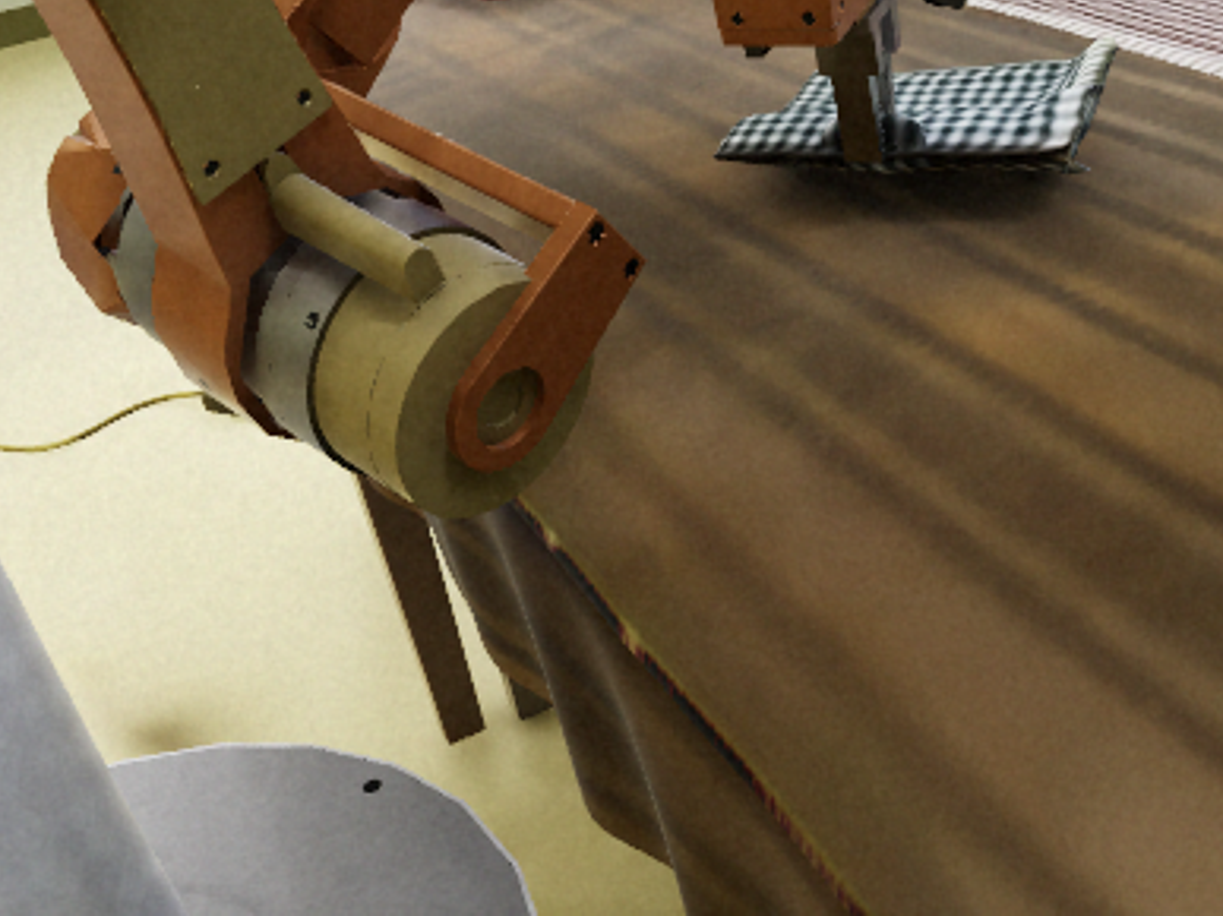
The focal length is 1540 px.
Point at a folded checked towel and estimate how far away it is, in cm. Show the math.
Pixel: (933, 115)
Edges: (718, 148), (1099, 103)
Apparent size = sqrt((1099 - 718)**2 + (148 - 103)**2) = 384 px
Real size ~ 16.2 cm
Distance from the camera = focal length * real size / apparent size = 1540 * 16.2 / 384 = 65.0 cm
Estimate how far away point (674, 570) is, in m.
0.45
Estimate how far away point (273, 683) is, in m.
1.64
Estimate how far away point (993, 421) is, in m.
0.50
